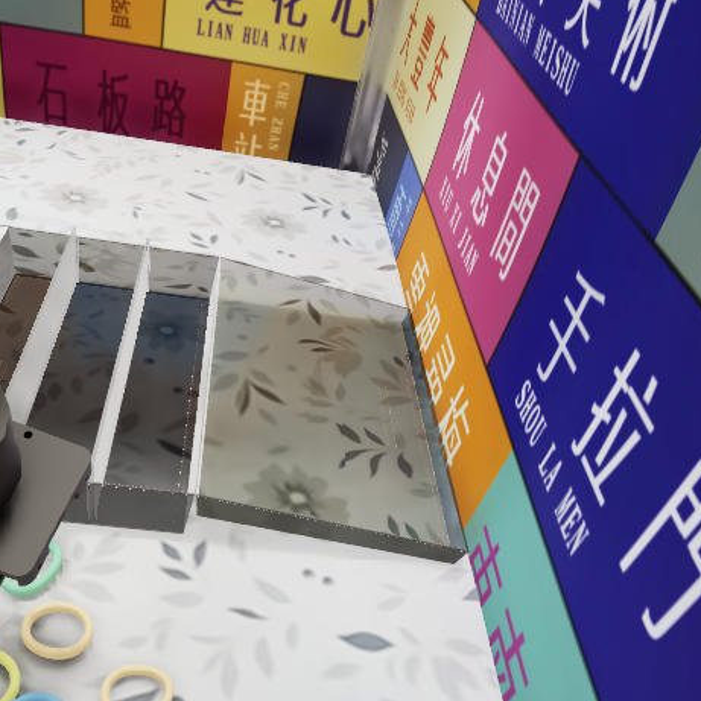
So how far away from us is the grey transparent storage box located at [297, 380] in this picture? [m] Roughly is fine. 0.63 metres.
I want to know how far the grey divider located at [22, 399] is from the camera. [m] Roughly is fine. 0.52 metres.
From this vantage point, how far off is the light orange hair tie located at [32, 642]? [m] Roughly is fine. 0.40 metres.
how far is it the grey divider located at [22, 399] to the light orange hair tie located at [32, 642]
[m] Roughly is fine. 0.19 metres.
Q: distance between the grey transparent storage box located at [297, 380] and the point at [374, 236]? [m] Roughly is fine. 0.33 metres.
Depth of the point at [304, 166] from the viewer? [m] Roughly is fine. 1.02 metres.
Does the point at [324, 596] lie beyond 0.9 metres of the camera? No.
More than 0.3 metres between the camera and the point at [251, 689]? Yes.
